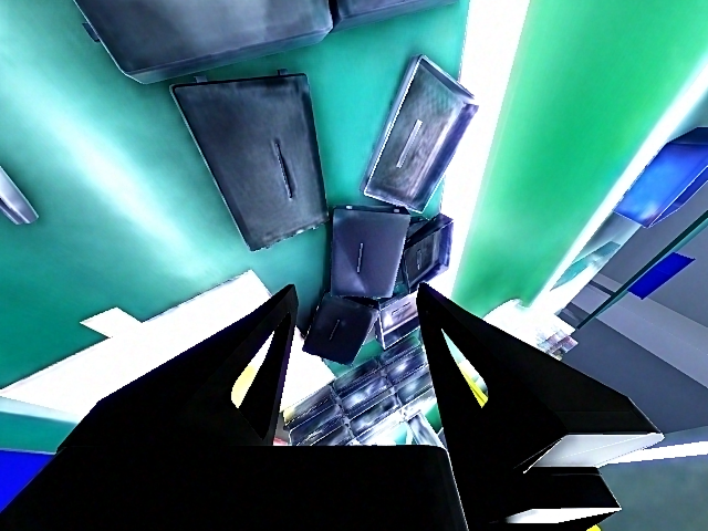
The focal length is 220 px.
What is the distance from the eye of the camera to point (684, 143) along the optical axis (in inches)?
13.95

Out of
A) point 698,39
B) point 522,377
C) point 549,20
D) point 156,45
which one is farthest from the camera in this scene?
point 698,39

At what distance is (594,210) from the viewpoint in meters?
0.41

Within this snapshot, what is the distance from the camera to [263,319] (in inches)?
3.07

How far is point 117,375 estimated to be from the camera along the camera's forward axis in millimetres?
158

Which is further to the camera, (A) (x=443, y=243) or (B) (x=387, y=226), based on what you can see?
(A) (x=443, y=243)

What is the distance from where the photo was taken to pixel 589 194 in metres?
0.35

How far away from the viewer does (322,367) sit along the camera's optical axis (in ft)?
0.96

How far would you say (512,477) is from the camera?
0.05 metres

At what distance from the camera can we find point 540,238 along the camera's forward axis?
1.226 feet

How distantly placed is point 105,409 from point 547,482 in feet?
0.31

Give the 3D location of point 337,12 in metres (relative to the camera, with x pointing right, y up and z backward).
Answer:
(-0.006, 0.101, -0.087)

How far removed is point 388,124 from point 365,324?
0.16m

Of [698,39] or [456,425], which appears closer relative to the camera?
[456,425]

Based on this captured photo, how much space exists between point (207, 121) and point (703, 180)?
0.79 m

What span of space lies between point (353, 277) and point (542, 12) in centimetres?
21.8

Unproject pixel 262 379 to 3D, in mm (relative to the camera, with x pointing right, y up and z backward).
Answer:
(-38, -48, -92)
